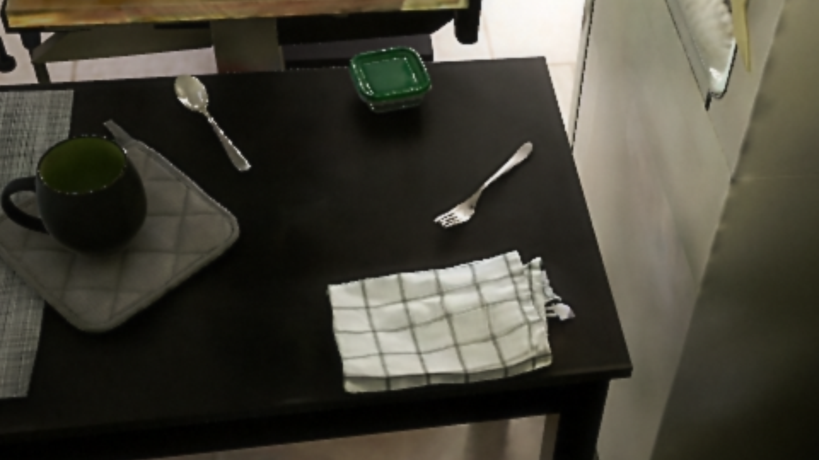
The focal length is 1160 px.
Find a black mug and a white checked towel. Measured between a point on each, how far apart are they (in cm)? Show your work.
Black mug: pixel (75, 171), depth ≈ 122.6 cm
White checked towel: pixel (398, 321), depth ≈ 119.0 cm
Gap in the image plane ≈ 37.9 cm
Depth gap = 122.6 - 119.0 = 3.6 cm
Straight-line distance = √(gap in the image plane² + depth gap²) = √(37.9² + 3.6²) = 38.1 cm
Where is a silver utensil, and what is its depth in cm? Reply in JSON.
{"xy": [195, 96], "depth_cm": 141.3}
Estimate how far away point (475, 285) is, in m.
1.216
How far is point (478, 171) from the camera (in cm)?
136.8
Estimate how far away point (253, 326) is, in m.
1.190
